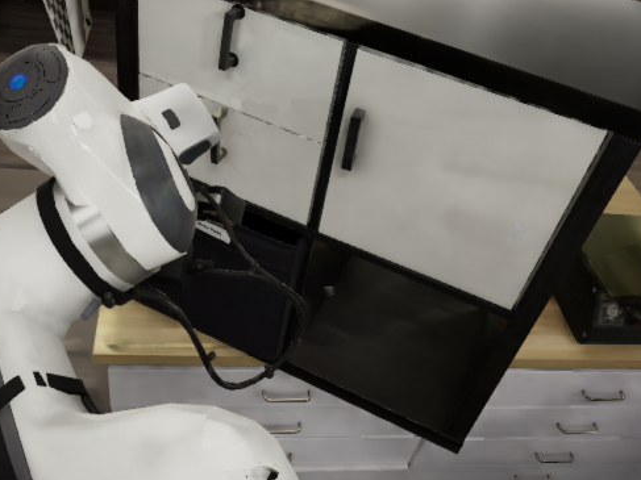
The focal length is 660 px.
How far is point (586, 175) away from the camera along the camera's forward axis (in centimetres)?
87.7

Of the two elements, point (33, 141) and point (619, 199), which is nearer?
point (33, 141)

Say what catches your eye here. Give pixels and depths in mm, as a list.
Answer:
- counter drawer [561,384]: 1583 mm

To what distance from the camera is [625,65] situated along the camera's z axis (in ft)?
2.838

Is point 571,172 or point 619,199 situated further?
point 619,199

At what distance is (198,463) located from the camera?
0.310 metres

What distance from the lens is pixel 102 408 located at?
2167 mm

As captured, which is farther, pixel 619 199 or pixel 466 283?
pixel 619 199

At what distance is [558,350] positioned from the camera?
1.540m

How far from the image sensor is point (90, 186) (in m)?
0.440

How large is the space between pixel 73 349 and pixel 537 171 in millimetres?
1914

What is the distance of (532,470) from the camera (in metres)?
1.888

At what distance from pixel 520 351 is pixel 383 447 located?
0.444 metres

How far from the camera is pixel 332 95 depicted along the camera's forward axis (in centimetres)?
93.1

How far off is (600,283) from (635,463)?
0.734 metres

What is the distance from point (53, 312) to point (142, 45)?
2.175ft

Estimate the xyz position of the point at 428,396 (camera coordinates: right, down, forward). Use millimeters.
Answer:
(214, 311, 1319)

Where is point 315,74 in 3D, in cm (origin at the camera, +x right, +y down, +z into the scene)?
(-0.8, -23.2, 92.3)
